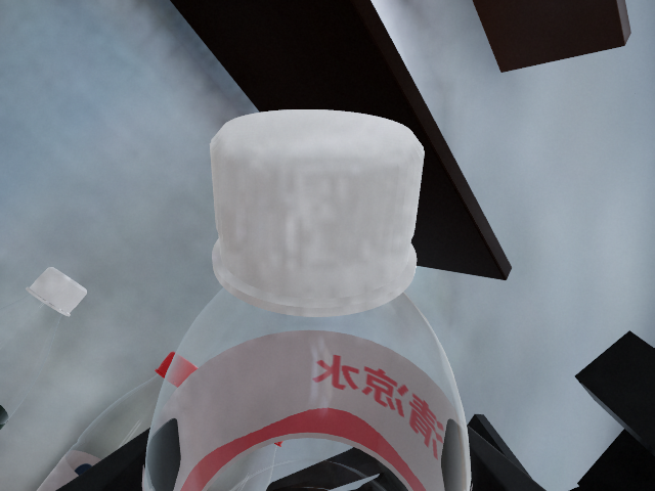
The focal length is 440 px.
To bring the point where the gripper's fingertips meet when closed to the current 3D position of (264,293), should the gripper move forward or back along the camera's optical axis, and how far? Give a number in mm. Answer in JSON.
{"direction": "back", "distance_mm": 46}

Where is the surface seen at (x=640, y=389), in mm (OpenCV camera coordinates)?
(98, 45, 137)

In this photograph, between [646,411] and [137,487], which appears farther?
[646,411]

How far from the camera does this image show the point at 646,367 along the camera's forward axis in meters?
0.14

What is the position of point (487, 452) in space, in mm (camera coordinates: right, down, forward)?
(31, 40, 84)

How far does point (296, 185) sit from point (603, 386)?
14.4 centimetres

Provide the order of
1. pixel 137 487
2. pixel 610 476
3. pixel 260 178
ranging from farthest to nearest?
1. pixel 610 476
2. pixel 137 487
3. pixel 260 178

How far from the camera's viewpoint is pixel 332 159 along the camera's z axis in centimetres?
5.1

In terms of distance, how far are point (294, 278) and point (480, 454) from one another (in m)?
0.06

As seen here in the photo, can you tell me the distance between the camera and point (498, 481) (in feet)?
0.24

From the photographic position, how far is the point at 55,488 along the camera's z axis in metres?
0.32

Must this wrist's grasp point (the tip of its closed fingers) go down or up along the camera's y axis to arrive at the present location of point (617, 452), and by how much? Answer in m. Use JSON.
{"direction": "down", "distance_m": 0.028}

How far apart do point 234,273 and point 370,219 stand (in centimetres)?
2.1

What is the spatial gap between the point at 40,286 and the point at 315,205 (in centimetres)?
30.8

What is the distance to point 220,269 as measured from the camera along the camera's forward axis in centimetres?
6.4

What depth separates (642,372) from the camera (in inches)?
5.49

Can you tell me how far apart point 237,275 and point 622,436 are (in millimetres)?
166

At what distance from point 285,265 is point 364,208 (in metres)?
0.01

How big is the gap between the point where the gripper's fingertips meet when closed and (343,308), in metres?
0.06

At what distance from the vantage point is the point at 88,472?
76mm

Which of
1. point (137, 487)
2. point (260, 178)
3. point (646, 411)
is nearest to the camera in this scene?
point (260, 178)

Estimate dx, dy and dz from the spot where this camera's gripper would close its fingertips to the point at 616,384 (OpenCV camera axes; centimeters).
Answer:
(9.8, -0.2, 3.7)

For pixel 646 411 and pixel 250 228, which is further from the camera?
pixel 646 411

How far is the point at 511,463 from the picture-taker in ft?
0.26

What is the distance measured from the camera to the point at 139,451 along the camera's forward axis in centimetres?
8.4

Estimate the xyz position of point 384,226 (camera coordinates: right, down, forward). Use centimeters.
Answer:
(0.7, -0.2, 5.7)

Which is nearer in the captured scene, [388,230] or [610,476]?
[388,230]
